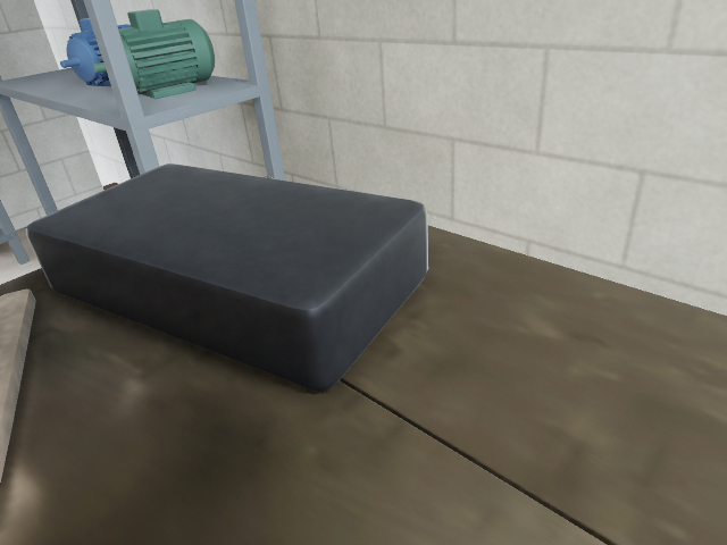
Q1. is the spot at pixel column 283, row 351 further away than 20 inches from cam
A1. Nope.

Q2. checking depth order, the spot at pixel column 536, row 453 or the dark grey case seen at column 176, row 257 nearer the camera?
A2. spot at pixel column 536, row 453

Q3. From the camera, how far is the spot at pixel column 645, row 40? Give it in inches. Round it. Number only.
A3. 33

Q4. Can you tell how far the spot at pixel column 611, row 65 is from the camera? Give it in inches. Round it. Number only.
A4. 35

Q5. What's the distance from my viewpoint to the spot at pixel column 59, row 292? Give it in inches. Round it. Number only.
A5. 13

